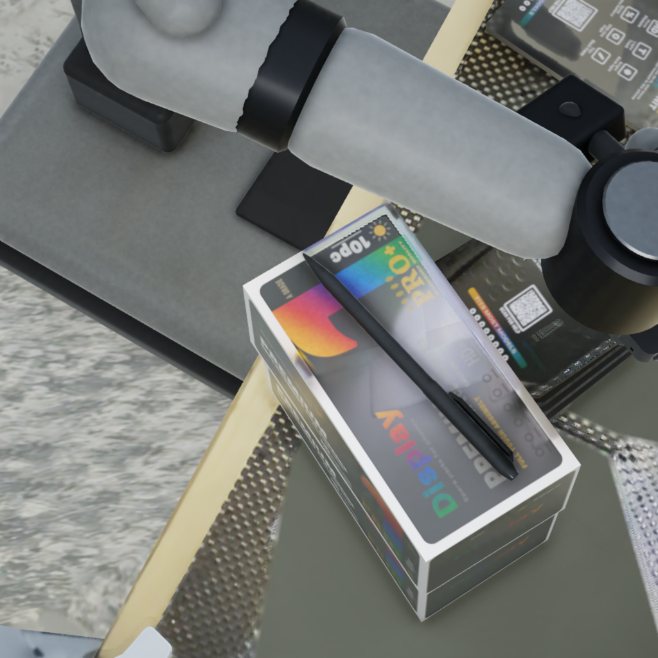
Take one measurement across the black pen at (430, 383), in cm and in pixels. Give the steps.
Actual size ≈ 16.9 cm
Edges: (312, 257), (517, 475)
Apparent size = √((517 - 312)² + (475 - 257)²) = 299 px
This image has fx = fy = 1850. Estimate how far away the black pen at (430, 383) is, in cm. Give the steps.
Distance from the camera = focal length · actual size / apparent size = 1850 · 16.9 / 299 = 104.6 cm
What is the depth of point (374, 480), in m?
1.012
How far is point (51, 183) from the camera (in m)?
1.951
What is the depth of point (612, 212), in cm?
75.6
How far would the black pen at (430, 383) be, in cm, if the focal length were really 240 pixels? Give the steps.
Distance from the camera = focal length · actual size / apparent size = 240 · 16.9 / 299 = 13.6 cm
